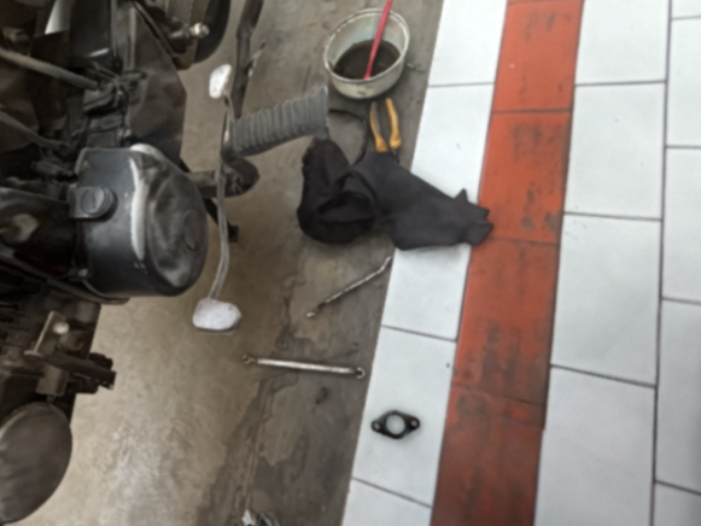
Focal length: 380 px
quick check: the ribbed rubber footpeg at column 258, row 130 or the dark cloth rag at column 424, row 216 closer to cam? -> The ribbed rubber footpeg
Farther one, pixel column 684, row 372 or the pedal at column 214, row 313? -> Pixel column 684, row 372
distance camera pixel column 227, row 349
In cm, please. -> 62.2 cm
